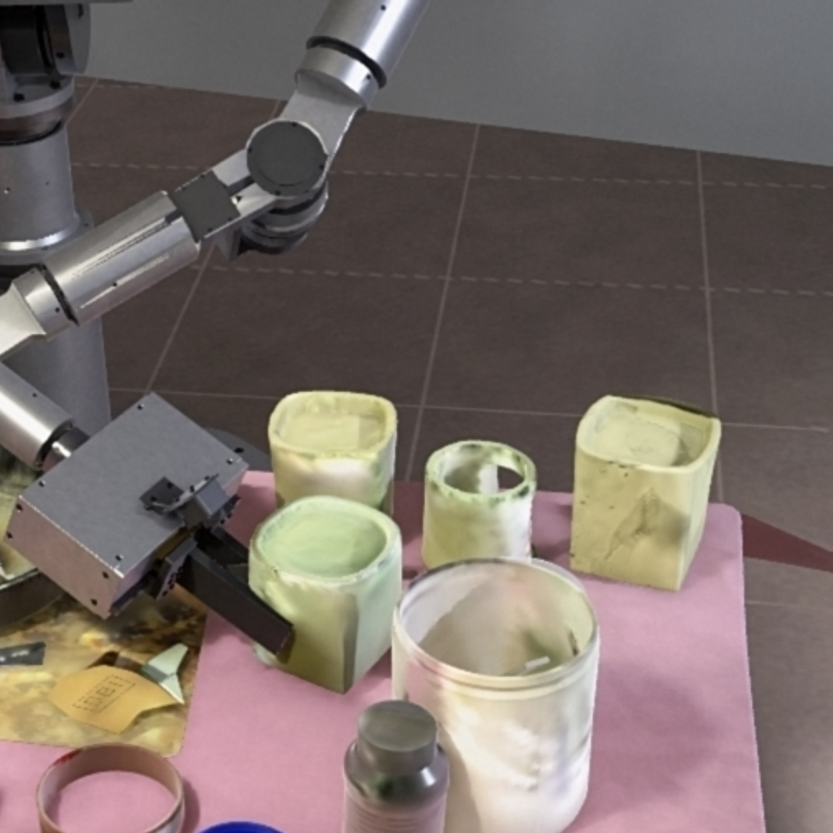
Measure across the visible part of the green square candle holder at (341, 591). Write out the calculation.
Real span ≈ 12.0 cm
Edge pixels: (325, 495), (325, 687)
Span in pixels = 687 - 495 = 192 px
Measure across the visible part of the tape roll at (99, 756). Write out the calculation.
Real span ≈ 8.4 cm
Edge pixels: (36, 806), (183, 806)
Span in pixels = 183 - 36 = 147 px
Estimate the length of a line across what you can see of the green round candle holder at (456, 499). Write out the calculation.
Real span ≈ 7.1 cm
Edge pixels: (424, 505), (531, 505)
Span in pixels = 531 - 424 = 107 px
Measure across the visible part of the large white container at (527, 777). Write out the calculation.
Real span ≈ 9.5 cm
Edge pixels: (420, 704), (594, 704)
Span in pixels = 594 - 420 = 174 px
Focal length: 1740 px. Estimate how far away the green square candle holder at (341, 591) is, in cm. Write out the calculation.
Depth = focal length × real span / span in pixels = 1740 × 12.0 / 192 = 108.8 cm
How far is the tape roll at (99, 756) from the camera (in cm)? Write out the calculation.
Depth = focal length × real span / span in pixels = 1740 × 8.4 / 147 = 99.4 cm
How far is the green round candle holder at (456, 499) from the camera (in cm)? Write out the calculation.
Depth = focal length × real span / span in pixels = 1740 × 7.1 / 107 = 115.5 cm
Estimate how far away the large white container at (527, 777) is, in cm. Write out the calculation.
Depth = focal length × real span / span in pixels = 1740 × 9.5 / 174 = 95.0 cm
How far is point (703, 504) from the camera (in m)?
1.15
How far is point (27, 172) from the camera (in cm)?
163.5
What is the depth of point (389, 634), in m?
1.10
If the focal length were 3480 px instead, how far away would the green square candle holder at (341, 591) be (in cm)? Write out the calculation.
Depth = focal length × real span / span in pixels = 3480 × 12.0 / 192 = 217.5 cm
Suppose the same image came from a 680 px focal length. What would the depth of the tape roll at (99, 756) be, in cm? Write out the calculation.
Depth = focal length × real span / span in pixels = 680 × 8.4 / 147 = 38.9 cm
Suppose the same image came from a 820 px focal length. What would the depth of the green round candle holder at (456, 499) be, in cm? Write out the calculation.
Depth = focal length × real span / span in pixels = 820 × 7.1 / 107 = 54.4 cm
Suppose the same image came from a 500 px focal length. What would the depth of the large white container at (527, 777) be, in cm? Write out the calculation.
Depth = focal length × real span / span in pixels = 500 × 9.5 / 174 = 27.3 cm
